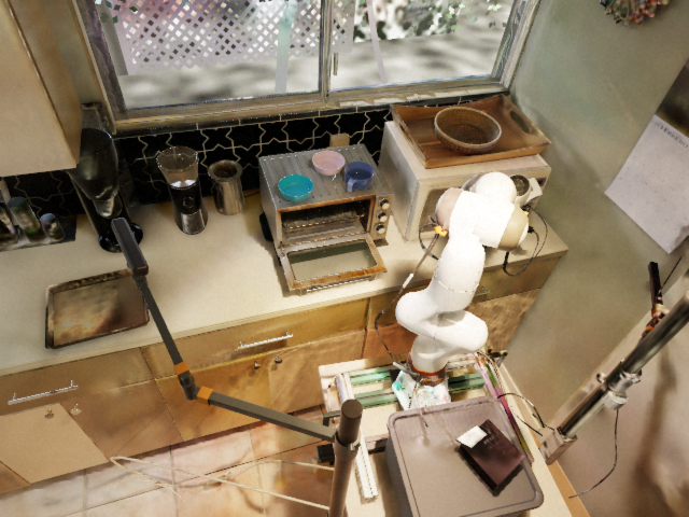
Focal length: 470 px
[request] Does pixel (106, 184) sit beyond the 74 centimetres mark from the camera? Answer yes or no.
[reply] yes
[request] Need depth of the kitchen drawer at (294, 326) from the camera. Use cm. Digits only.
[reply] 168
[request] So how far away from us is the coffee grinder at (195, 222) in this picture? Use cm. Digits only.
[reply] 174
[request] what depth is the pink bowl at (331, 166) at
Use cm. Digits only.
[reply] 170
